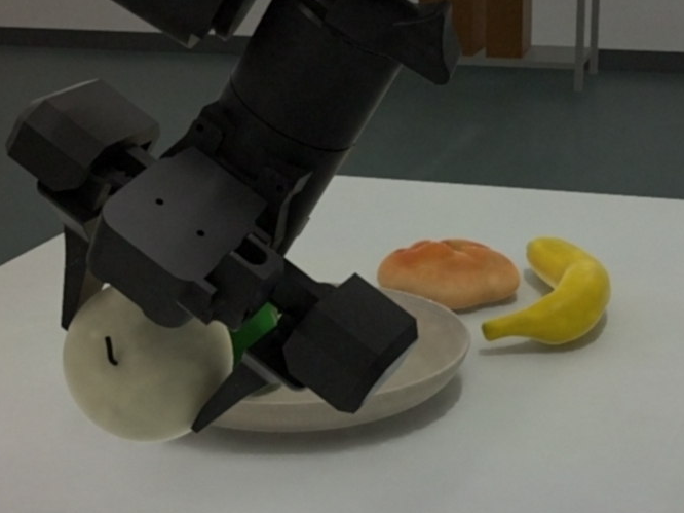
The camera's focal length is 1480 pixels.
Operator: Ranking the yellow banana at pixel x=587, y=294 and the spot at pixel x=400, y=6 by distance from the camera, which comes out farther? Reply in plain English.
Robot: The yellow banana at pixel x=587, y=294 sits farther back.
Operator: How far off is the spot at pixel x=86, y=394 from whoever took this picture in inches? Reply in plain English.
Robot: The depth is 25.2 inches.
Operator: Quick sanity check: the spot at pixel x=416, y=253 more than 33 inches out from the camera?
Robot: Yes
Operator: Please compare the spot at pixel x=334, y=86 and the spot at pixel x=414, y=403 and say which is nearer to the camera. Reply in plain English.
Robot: It looks like the spot at pixel x=334, y=86 is nearer.
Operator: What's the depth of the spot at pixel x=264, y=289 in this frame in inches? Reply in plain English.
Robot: It's roughly 21.8 inches from the lens.
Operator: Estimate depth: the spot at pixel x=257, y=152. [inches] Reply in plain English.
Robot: Looks like 22.8 inches.
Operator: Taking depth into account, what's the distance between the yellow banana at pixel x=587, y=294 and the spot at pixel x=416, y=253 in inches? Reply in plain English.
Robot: My estimate is 5.8 inches.
